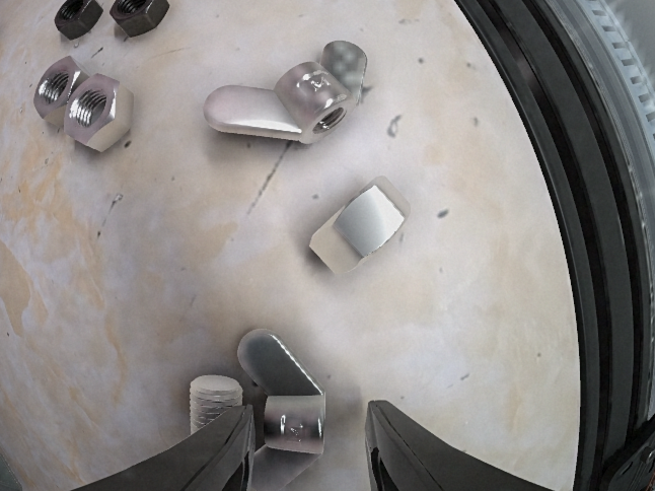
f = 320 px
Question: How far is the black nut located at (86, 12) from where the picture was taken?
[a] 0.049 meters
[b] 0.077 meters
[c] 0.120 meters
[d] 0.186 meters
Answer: b

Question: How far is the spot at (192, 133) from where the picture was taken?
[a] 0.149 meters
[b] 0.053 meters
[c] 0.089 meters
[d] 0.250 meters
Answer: c

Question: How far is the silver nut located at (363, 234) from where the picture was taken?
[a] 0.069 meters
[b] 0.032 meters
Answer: a

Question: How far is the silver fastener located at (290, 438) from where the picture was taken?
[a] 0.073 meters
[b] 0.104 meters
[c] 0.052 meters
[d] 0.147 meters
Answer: a

